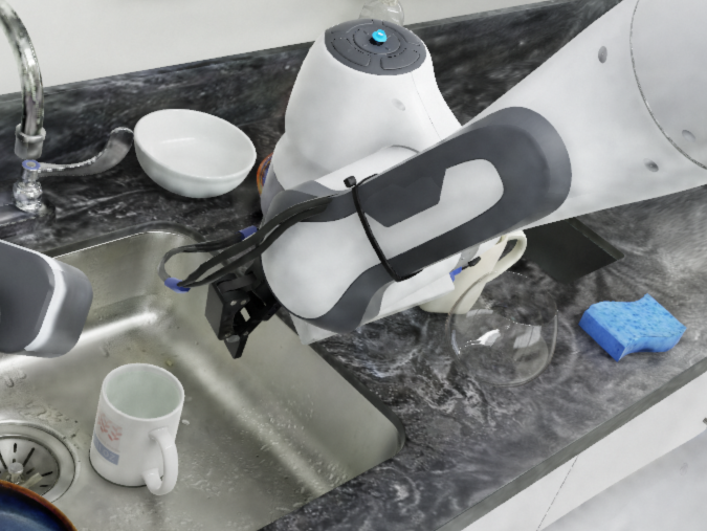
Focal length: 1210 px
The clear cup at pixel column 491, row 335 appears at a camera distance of 4.0 feet.
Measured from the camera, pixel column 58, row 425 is 4.1 feet away.
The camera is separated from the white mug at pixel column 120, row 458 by 3.9 feet.
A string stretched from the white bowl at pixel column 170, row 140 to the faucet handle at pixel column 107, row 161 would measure 0.6 feet.
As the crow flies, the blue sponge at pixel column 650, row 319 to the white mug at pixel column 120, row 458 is 2.1 feet.
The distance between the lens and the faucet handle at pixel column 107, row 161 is 4.2 feet.
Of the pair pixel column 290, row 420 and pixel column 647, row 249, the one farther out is pixel column 647, row 249.
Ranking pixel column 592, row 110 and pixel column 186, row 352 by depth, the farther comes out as pixel column 186, row 352.
